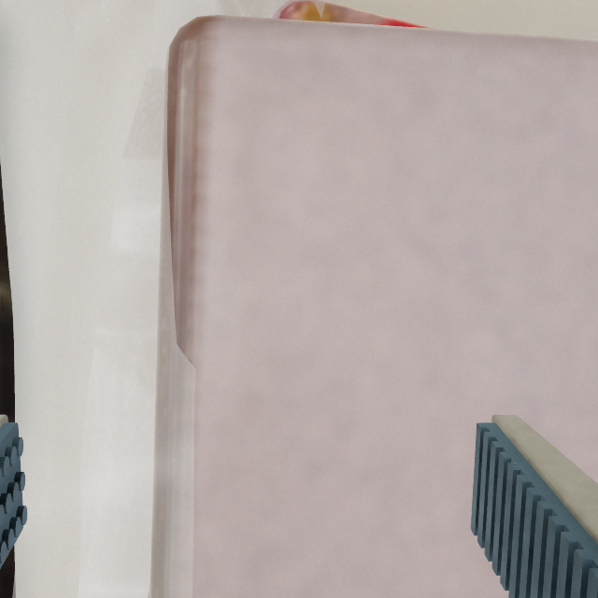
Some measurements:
[request] Determine how far the end effector tips are from the point at (223, 545).
A: 1.6cm
B: 3.5cm
C: 7.5cm
[reply] C
